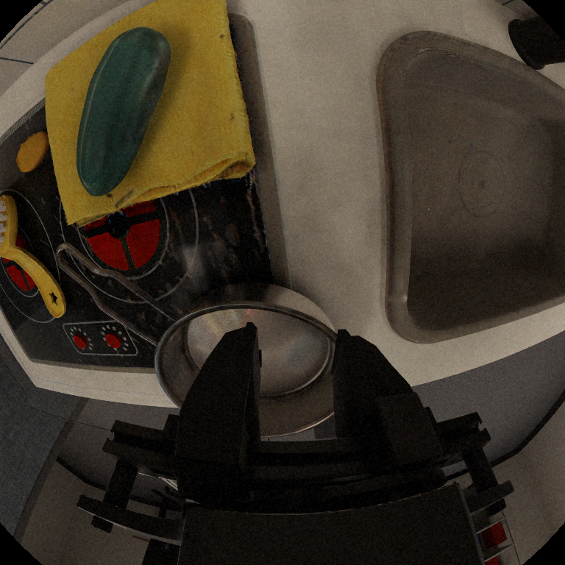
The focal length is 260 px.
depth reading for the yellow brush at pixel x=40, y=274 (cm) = 12
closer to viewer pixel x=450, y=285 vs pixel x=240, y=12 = pixel x=240, y=12
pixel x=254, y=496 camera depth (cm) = 22
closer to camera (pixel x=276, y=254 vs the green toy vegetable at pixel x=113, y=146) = green toy vegetable at pixel x=113, y=146
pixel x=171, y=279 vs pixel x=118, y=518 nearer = pixel x=118, y=518
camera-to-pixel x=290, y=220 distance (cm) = 11
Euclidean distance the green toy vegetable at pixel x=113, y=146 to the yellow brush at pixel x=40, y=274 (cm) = 12
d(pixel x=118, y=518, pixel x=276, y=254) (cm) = 11
